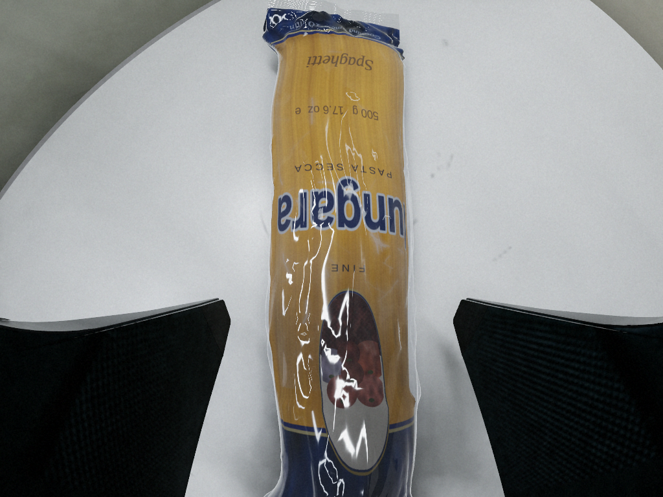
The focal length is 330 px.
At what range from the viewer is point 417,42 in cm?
18.2

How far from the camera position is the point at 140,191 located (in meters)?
0.156

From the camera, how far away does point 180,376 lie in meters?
0.068

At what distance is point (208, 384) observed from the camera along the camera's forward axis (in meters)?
0.083

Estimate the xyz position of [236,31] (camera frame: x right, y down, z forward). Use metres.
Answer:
(-0.067, -0.152, 0.186)

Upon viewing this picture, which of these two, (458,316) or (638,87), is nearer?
(458,316)

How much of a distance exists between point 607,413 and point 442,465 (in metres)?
0.116

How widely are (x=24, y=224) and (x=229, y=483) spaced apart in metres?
0.210

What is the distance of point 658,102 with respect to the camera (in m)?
0.183

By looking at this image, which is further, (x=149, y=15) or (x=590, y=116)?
(x=149, y=15)

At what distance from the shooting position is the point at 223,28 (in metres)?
0.188

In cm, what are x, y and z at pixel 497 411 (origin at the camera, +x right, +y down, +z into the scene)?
(4.3, 4.2, 7.0)

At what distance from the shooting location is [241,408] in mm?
130

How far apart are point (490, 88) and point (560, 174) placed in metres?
0.069

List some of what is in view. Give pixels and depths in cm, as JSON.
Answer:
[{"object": "pasta bag", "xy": [353, 409], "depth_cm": 9.6}]

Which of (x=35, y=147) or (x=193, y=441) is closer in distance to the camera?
(x=193, y=441)

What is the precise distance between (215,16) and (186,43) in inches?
1.32

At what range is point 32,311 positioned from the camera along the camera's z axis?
13.9cm
